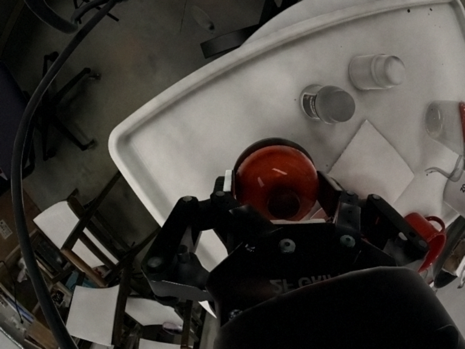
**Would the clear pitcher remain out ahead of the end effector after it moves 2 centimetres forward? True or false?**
true

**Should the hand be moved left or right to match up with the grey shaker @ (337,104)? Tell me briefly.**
The grey shaker @ (337,104)? right.

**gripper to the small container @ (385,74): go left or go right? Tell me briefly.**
Should be right.

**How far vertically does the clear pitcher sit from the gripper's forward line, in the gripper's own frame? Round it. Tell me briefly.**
A correction of 7 centimetres up.

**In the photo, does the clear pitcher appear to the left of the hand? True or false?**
false

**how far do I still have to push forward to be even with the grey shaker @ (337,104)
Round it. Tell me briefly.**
About 1 centimetre.

